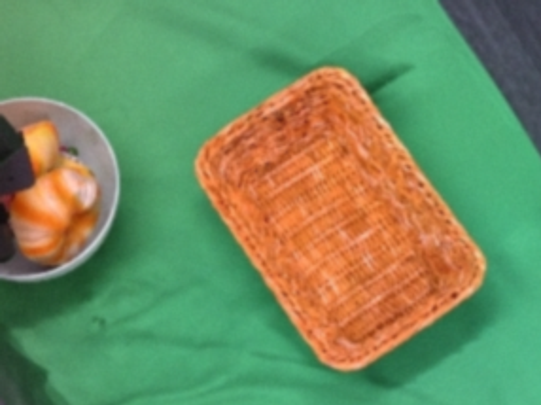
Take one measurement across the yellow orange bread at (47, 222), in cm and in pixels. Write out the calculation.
Real size: about 10.7 cm
Edges: (26, 255), (83, 170)
Apparent size = sqrt((83 - 26)^2 + (255 - 170)^2) = 102 px
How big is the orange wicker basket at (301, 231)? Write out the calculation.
Real size: about 29.8 cm
Edges: (259, 104), (418, 331)
Apparent size = sqrt((418 - 259)^2 + (331 - 104)^2) = 277 px
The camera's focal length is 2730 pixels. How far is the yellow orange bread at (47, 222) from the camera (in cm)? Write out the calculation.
Depth = focal length * real size / apparent size = 2730 * 10.7 / 102 = 286.4 cm
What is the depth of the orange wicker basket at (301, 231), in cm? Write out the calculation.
Depth = focal length * real size / apparent size = 2730 * 29.8 / 277 = 293.7 cm
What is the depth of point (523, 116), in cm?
370.7
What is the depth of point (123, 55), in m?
3.00
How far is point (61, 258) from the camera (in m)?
2.89
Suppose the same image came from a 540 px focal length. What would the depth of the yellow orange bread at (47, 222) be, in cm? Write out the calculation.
Depth = focal length * real size / apparent size = 540 * 10.7 / 102 = 56.6 cm
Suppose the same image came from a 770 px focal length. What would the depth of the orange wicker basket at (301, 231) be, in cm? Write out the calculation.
Depth = focal length * real size / apparent size = 770 * 29.8 / 277 = 82.8 cm
